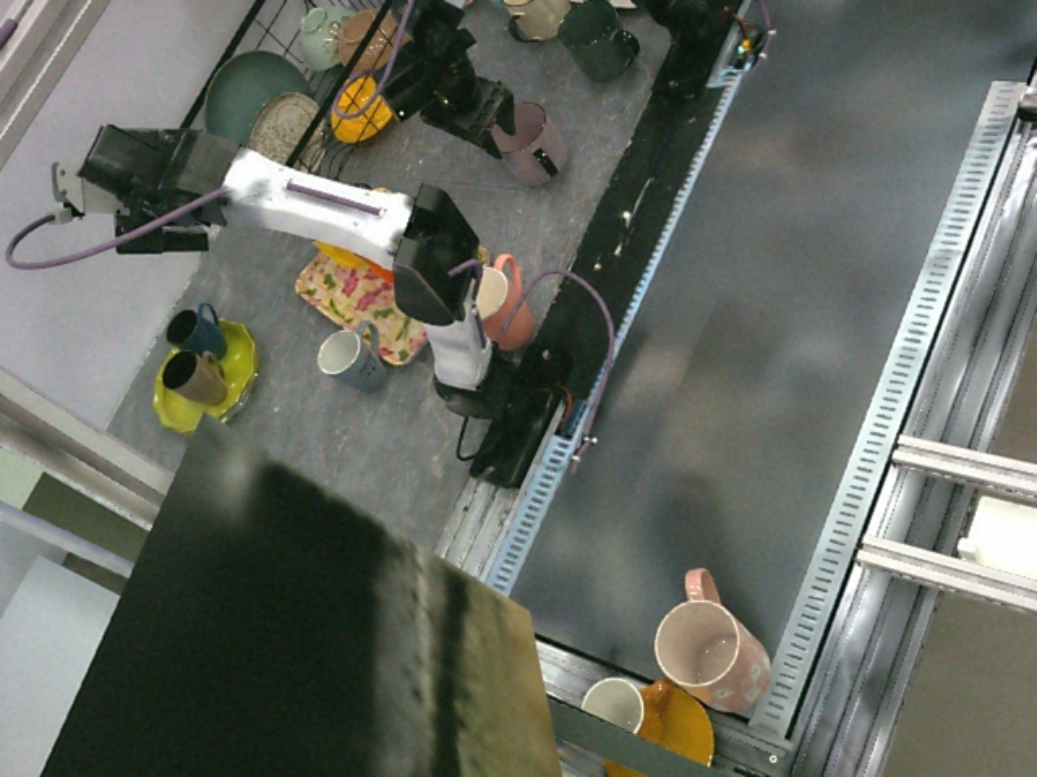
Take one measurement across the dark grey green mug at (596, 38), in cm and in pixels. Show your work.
Physical span ≈ 12.1 cm
Edge pixels: (573, 6), (622, 74)
Apparent span = √((622 − 573)² + (74 − 6)²) = 84 px
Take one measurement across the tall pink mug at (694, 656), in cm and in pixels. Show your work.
Physical span ≈ 9.1 cm
Edge pixels: (668, 676), (740, 623)
Apparent span = √((740 − 668)² + (676 − 623)²) = 89 px
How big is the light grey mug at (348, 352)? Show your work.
Physical span ≈ 8.7 cm
Edge pixels: (344, 330), (357, 391)
Apparent span = √((357 − 344)² + (391 − 330)²) = 62 px
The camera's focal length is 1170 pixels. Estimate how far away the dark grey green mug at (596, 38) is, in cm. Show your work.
Depth = focal length × physical span / apparent span = 1170 × 12.1 / 84 = 168.5 cm
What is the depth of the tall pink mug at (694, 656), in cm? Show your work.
Depth = focal length × physical span / apparent span = 1170 × 9.1 / 89 = 119.6 cm
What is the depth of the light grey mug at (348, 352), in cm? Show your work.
Depth = focal length × physical span / apparent span = 1170 × 8.7 / 62 = 164.2 cm
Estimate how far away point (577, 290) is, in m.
1.58
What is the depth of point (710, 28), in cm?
162.3
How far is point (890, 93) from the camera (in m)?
1.49
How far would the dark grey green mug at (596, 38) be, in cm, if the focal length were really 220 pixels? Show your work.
Depth = focal length × physical span / apparent span = 220 × 12.1 / 84 = 31.7 cm
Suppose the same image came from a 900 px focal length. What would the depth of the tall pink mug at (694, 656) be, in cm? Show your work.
Depth = focal length × physical span / apparent span = 900 × 9.1 / 89 = 92.0 cm
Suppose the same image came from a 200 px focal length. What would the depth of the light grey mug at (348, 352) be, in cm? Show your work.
Depth = focal length × physical span / apparent span = 200 × 8.7 / 62 = 28.1 cm
